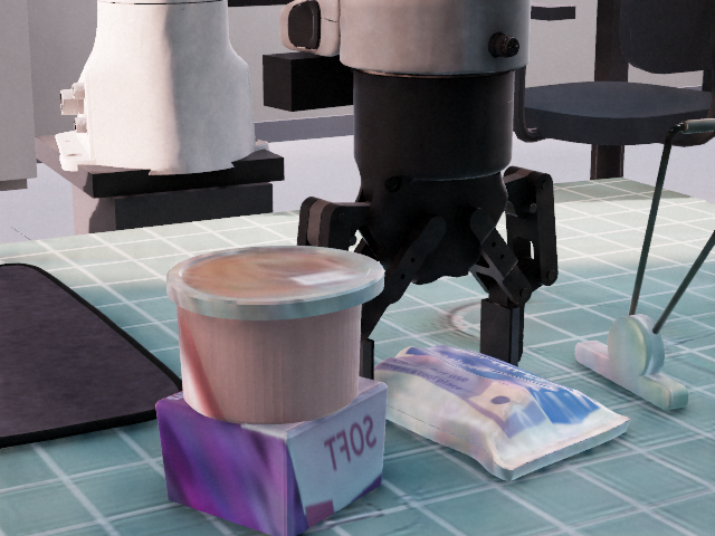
Is the purple box located at (254, 487) more remote from the camera than the spot at pixel (282, 222)?
nope
Could you estimate how far the spot at pixel (60, 259) is from the camera?
Estimated at 38.1 inches.
I need to know if the spot at pixel (527, 21) is closer than 10 inches to the camera.
nope
Compare the spot at pixel (199, 69) with the spot at pixel (429, 369): which one is closer to the camera?
The spot at pixel (429, 369), by the look of it.
Is the spot at pixel (115, 402) out past 10 inches from the camera?
yep
